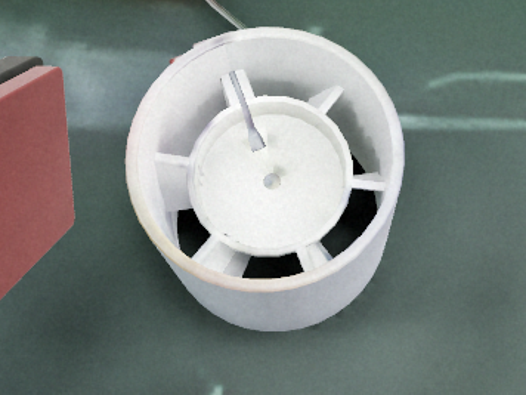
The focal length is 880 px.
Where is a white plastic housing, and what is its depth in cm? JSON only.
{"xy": [214, 126], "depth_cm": 19.4}
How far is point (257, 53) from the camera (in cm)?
19.3
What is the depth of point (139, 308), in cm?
21.7
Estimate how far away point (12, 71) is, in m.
0.10
